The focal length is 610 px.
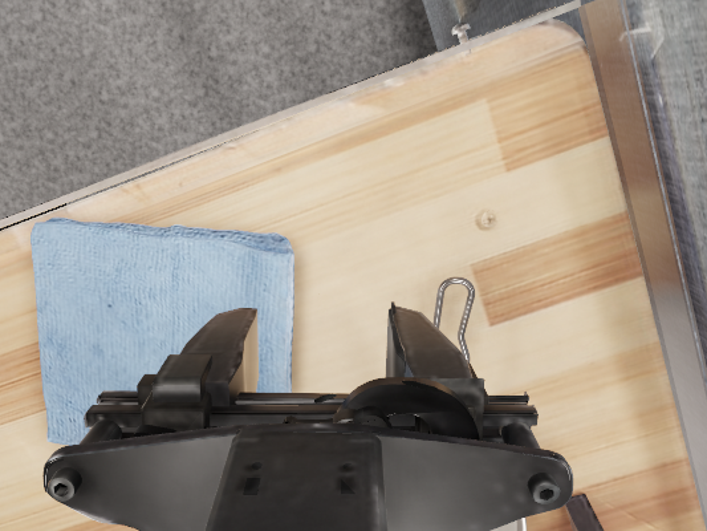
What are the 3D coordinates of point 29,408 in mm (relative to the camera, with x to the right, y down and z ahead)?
(-146, 64, 271)

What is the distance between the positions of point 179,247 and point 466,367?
5.80 inches

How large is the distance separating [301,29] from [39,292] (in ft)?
2.06

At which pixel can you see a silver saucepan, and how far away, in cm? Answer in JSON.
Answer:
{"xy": [463, 317], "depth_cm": 23.2}

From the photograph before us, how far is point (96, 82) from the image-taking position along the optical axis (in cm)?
80.3

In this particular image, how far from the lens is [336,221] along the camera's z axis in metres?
0.25

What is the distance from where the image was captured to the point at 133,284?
24.8cm

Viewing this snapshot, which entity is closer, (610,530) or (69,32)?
(610,530)

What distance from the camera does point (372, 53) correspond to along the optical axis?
797 mm

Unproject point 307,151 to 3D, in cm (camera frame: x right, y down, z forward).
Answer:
(-1.8, -4.5, 24.0)

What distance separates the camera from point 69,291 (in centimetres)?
24.9

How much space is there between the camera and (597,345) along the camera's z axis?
265 mm

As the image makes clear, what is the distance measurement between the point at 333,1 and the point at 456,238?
625 mm

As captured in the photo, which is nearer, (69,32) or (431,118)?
(431,118)

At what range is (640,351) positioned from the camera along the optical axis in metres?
0.27

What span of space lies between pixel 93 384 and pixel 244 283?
0.269ft

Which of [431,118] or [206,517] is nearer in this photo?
[206,517]

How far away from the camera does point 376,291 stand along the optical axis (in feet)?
0.84
